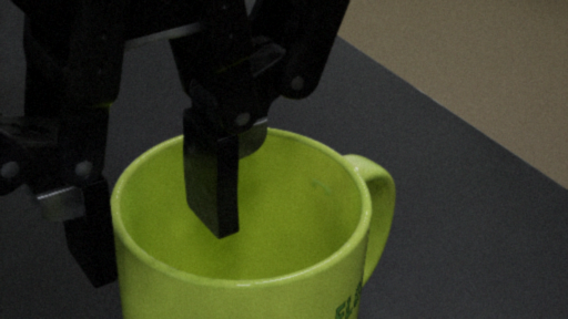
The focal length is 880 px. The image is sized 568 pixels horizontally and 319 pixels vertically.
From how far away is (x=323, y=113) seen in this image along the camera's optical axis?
1.673 ft

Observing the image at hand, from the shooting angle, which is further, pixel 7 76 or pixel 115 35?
pixel 7 76

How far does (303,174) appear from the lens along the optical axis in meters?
0.323

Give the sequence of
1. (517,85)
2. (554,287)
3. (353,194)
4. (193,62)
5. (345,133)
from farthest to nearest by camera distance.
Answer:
(517,85), (345,133), (554,287), (353,194), (193,62)

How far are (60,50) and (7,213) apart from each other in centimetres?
22.9

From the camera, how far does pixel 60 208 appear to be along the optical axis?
0.759 ft

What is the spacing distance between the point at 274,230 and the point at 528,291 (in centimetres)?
12.7

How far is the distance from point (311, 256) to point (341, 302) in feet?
0.210

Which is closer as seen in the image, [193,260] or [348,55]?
[193,260]

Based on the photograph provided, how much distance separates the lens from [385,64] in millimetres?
2000

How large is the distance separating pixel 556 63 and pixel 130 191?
1877 mm

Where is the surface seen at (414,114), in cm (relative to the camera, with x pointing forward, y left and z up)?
(51.2, -7.6, 2.6)

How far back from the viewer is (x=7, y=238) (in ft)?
1.350

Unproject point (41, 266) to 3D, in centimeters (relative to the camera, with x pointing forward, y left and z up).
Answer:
(39.7, 11.0, -4.9)

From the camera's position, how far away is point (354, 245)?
0.886 feet

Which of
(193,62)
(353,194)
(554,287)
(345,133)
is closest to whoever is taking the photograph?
(193,62)

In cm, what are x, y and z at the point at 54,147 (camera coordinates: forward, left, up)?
(22.1, 5.8, 0.3)

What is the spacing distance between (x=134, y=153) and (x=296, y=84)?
0.779ft

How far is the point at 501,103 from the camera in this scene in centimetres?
187.6

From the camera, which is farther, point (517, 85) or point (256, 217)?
point (517, 85)

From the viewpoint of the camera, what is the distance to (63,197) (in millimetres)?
230

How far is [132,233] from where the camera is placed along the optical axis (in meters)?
0.306

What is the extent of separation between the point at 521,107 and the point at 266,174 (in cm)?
162.1
